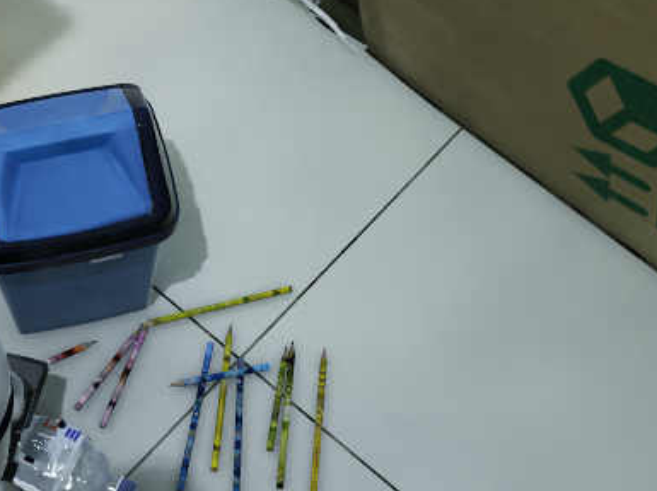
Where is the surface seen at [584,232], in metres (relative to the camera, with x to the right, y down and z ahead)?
(0.300, -0.014, 1.609)

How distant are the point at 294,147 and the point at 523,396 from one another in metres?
0.400

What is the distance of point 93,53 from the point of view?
5.389 feet

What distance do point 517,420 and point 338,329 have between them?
22.1cm

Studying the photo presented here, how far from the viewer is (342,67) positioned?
65.99 inches

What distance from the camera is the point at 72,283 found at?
4.455ft

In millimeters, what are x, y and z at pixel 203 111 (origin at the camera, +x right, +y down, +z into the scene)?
(-151, -162, 1623)

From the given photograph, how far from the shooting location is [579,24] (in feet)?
4.406

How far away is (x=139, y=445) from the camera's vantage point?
1422 millimetres

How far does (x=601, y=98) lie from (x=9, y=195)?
60.9 centimetres

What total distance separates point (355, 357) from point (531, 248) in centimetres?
25.6

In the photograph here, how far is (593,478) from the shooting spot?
1.469 metres

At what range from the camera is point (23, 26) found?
1.649m

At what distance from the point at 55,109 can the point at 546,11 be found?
495 millimetres

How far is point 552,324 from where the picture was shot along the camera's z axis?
154.8 centimetres

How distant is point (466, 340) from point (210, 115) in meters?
0.410

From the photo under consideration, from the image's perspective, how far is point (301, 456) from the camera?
143.9 centimetres

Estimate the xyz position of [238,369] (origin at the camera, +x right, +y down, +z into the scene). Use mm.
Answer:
(-99, 135, 1461)
